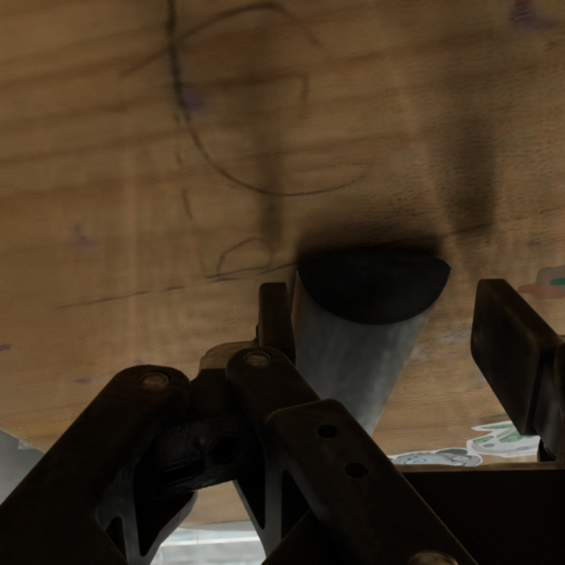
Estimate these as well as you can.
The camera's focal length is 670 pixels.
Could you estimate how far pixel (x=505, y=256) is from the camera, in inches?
6.6 in
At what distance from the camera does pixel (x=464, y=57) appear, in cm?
11.4 cm
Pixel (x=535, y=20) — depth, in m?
0.108 m
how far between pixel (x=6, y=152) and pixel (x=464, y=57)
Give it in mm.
87 mm
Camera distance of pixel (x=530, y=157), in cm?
13.7 cm
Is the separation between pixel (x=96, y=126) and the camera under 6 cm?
nope
